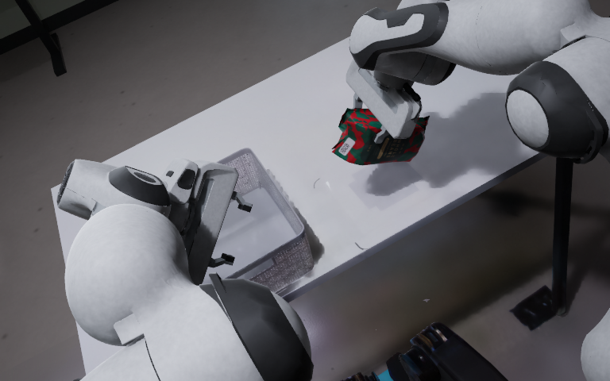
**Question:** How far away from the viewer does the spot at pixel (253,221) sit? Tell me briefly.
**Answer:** 145 centimetres, roughly.

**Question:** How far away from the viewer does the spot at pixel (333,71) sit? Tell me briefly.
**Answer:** 180 centimetres, roughly.

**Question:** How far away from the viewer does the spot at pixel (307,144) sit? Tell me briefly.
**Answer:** 160 centimetres, roughly.

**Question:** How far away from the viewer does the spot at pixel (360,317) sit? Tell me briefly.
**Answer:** 209 centimetres, roughly.

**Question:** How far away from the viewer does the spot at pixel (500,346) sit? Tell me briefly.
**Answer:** 188 centimetres, roughly.

